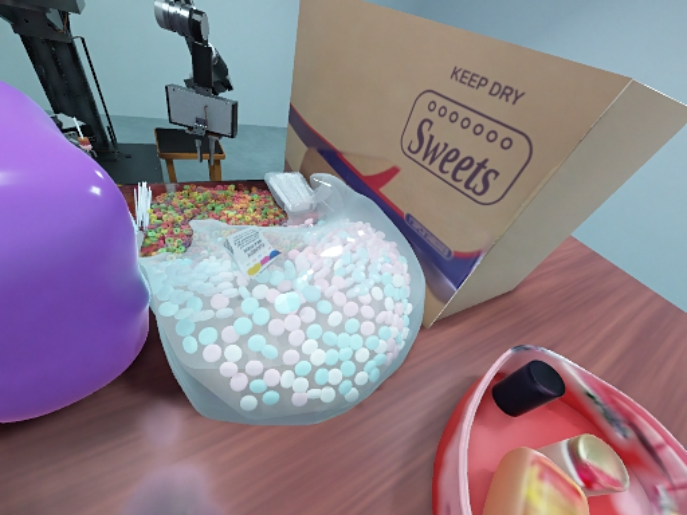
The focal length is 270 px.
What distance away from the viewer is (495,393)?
0.54 m

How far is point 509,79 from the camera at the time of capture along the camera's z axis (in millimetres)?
396

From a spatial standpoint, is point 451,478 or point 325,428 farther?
point 325,428

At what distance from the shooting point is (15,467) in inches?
12.89

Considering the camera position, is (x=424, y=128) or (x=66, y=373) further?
(x=424, y=128)

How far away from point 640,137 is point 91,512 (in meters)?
0.95

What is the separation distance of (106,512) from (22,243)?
0.34m

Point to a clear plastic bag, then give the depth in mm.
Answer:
(321, 334), 364 mm

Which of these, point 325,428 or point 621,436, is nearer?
point 325,428

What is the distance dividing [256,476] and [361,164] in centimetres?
65.9

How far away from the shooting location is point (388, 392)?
1.662 feet

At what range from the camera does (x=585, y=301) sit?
888mm

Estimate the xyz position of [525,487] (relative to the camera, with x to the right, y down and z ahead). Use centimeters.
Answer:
(24.1, 30.4, 35.2)

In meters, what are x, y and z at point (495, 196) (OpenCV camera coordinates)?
(0.263, -0.105, 0.459)

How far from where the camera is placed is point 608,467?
387 mm

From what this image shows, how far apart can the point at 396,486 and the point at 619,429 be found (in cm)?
47.6

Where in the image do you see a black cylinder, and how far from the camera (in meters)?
[546,382], 0.466 meters

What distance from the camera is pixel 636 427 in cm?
50.2

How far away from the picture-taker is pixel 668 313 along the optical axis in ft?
3.16
